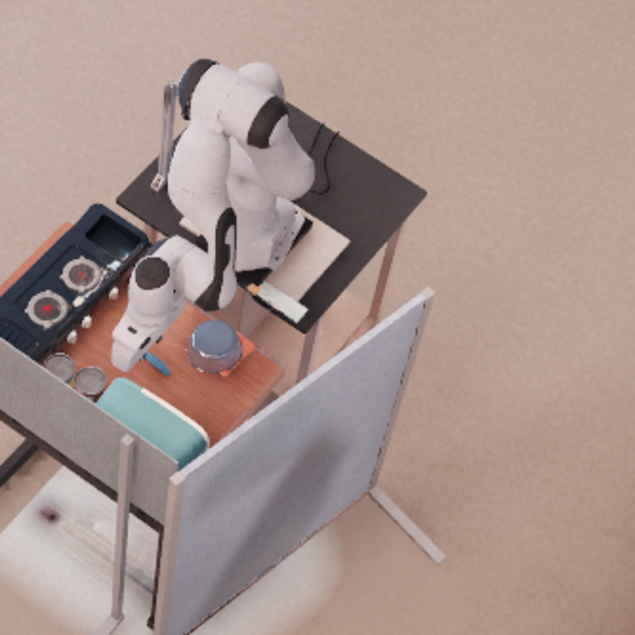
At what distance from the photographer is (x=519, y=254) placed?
17.018 feet

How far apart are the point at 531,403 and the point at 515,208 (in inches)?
23.88

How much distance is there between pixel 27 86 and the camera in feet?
17.366

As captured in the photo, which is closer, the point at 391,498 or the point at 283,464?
the point at 283,464

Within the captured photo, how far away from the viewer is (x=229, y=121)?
11.703 feet

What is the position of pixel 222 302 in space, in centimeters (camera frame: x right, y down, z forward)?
(-18.7, -3.0, 380.0)

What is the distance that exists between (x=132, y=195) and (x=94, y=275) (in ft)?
0.866

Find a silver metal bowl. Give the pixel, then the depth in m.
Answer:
(222, 346), 4.035 m

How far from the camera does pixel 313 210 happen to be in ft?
14.157

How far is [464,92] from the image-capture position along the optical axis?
5457 mm

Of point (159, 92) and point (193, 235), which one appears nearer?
point (193, 235)

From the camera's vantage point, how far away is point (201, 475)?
377.4 cm

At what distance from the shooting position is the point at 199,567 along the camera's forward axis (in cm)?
419.8

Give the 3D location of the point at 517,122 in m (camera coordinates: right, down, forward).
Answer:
(0.563, -0.547, 5.421)

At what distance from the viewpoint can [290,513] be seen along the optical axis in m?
4.409

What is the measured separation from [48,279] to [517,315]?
4.867 ft

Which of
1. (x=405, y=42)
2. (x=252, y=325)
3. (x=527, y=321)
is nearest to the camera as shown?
(x=252, y=325)

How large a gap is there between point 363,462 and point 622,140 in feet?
4.729
